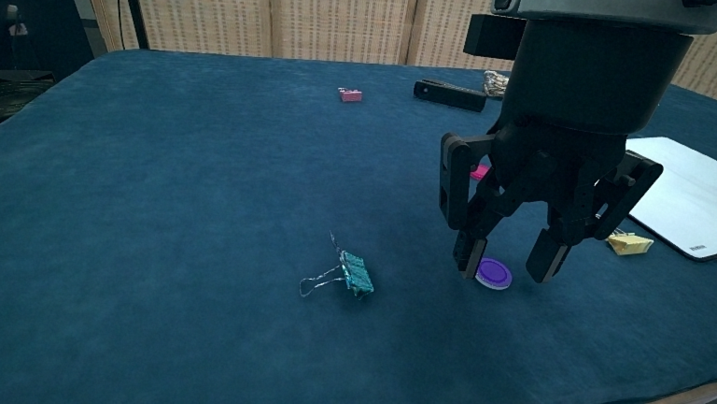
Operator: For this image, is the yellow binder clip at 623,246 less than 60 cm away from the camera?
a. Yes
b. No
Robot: a
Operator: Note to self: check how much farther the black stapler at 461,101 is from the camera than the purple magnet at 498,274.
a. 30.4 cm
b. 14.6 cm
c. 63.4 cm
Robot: a
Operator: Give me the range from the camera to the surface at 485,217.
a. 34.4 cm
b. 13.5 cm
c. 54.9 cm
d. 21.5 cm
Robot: d
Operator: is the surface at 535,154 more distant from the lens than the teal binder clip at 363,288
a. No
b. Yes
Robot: a
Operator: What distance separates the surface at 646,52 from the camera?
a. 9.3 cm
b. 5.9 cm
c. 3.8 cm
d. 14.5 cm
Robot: d
